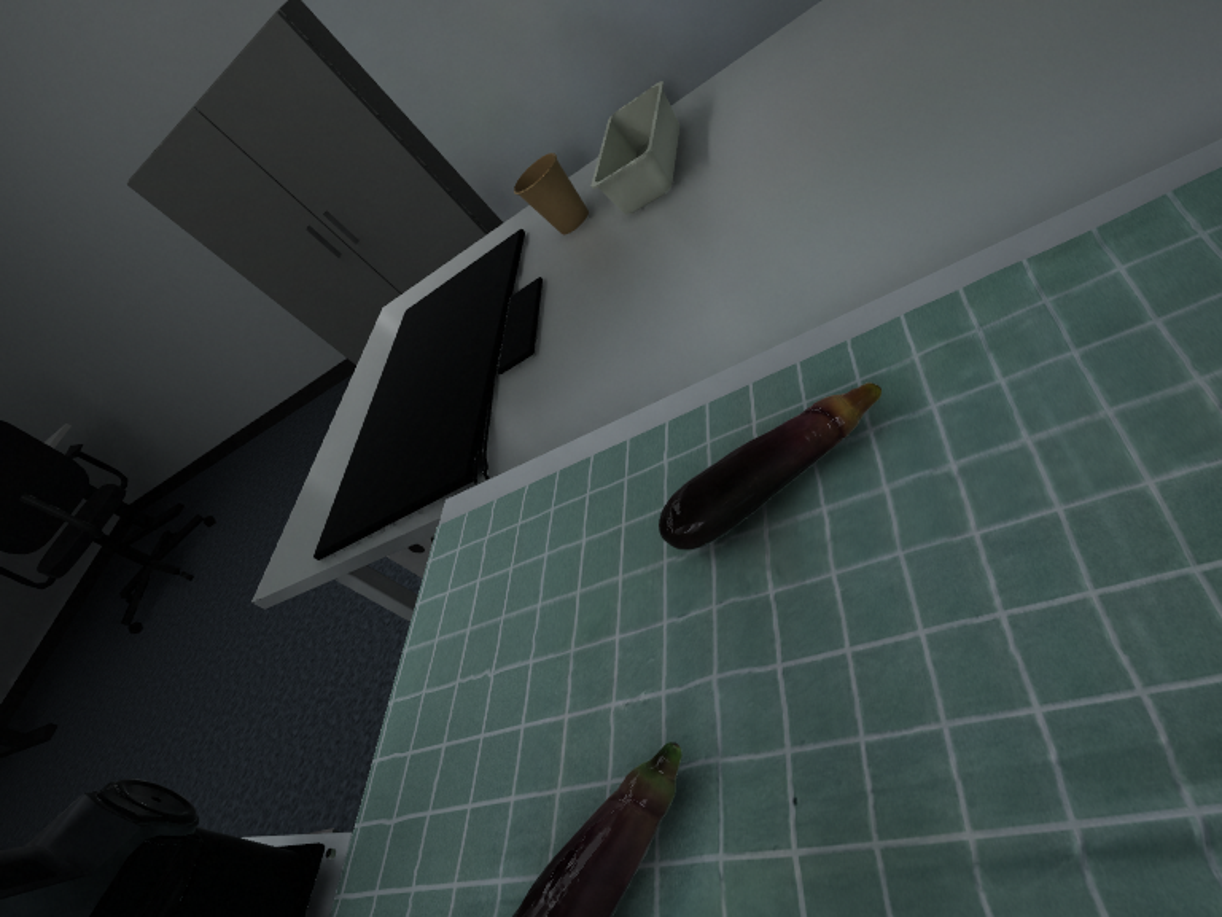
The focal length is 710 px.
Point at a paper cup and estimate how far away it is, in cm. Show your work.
Location: (543, 188)
Edges: (528, 167), (583, 222)
Span in pixels = √((583 − 528)² + (222 − 167)²) = 78 px
True span ≈ 11.3 cm
Distance from the camera = focal length × true span / span in pixels = 710 × 11.3 / 78 = 102.9 cm
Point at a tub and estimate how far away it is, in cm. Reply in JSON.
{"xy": [638, 144], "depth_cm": 103.4}
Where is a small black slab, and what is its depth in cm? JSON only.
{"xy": [511, 347], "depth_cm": 90.4}
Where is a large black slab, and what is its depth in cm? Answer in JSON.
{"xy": [409, 444], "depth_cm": 91.4}
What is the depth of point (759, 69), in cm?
94.8
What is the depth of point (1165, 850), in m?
0.259
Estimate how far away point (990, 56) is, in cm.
65.2
